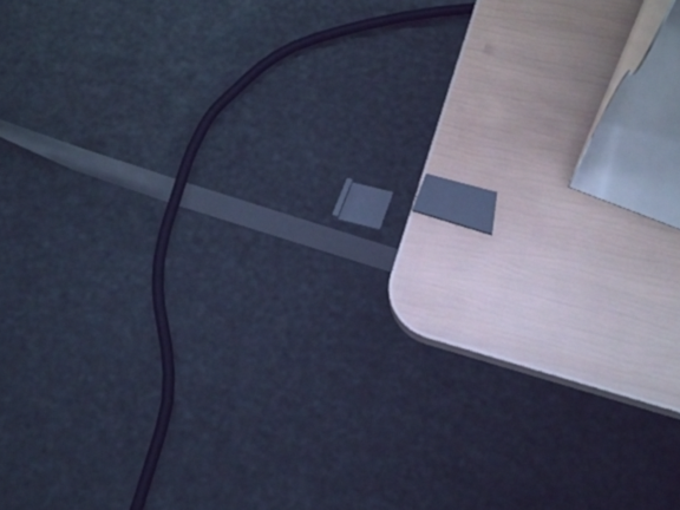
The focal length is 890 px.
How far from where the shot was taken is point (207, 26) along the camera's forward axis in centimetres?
116.7

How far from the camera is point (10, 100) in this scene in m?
1.151

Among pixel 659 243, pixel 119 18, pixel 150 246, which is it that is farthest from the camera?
pixel 119 18

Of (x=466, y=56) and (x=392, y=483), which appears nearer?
(x=466, y=56)

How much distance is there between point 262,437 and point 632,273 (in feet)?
2.127

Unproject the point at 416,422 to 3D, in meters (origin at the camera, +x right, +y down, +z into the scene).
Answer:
(0.087, 0.190, 1.008)

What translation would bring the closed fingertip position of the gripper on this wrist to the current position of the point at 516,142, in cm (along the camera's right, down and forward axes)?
(9.3, -7.5, 38.0)

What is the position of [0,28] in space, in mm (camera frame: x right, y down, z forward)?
(-445, -297, 1182)

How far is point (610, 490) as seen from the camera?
975 mm

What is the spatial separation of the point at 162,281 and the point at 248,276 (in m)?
0.101

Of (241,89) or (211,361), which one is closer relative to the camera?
(211,361)

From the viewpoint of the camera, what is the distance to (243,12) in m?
1.170

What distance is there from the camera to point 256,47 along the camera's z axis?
115.4 centimetres

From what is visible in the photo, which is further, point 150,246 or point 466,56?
point 150,246

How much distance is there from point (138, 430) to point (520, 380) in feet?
1.443

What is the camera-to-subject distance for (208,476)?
39.52 inches

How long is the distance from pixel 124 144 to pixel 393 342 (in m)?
0.421

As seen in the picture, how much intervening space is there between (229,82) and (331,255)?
0.268 m

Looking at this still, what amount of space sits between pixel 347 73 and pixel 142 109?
0.869ft

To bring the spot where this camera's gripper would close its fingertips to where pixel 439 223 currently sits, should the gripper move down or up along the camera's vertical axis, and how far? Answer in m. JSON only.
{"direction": "up", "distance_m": 0.032}

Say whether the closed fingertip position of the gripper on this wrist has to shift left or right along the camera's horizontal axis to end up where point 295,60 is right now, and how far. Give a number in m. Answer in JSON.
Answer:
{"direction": "left", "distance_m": 0.057}

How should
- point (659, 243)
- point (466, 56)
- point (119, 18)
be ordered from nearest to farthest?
point (659, 243)
point (466, 56)
point (119, 18)

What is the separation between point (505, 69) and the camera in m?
0.477

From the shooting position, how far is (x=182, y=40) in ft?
3.815

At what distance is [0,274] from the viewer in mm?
1085

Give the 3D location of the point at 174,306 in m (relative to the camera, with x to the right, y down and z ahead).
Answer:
(-0.197, 0.061, 1.062)

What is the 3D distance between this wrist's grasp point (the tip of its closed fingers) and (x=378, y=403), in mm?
945
